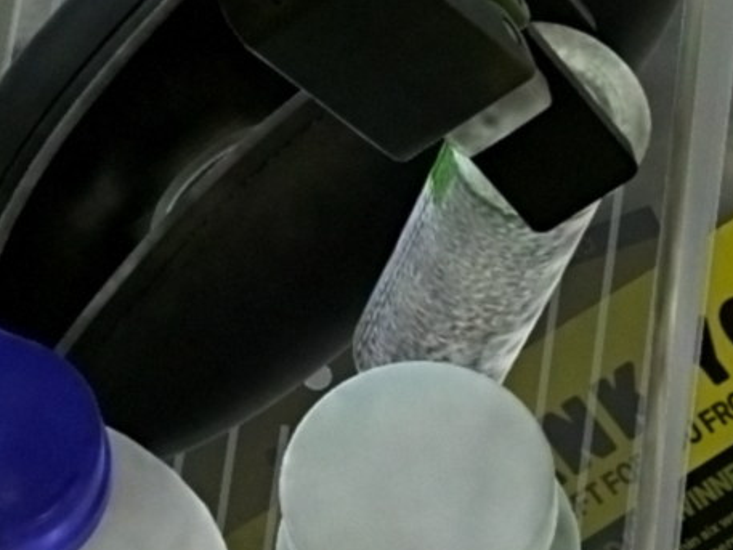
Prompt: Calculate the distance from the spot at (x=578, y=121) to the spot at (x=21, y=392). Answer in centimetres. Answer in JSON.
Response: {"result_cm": 10.2}

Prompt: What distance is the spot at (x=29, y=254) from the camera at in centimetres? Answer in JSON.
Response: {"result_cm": 103.1}

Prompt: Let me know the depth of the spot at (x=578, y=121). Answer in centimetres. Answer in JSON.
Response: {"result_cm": 88.6}

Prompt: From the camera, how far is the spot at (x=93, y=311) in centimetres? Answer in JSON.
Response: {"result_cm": 97.5}

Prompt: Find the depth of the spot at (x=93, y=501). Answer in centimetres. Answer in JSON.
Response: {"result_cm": 87.4}

